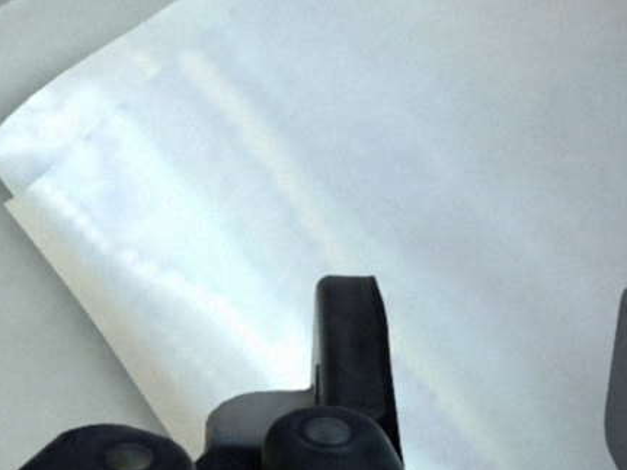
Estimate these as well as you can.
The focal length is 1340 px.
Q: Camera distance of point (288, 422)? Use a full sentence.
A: Point (288, 422) sits 12.6 cm from the camera.
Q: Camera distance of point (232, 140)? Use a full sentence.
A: Point (232, 140) sits 31.9 cm from the camera.
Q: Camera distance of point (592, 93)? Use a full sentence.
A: Point (592, 93) sits 30.7 cm from the camera.
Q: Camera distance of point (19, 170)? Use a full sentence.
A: Point (19, 170) sits 30.9 cm from the camera.
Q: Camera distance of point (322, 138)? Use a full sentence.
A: Point (322, 138) sits 32.1 cm from the camera.
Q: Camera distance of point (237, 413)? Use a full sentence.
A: Point (237, 413) sits 13.9 cm from the camera.
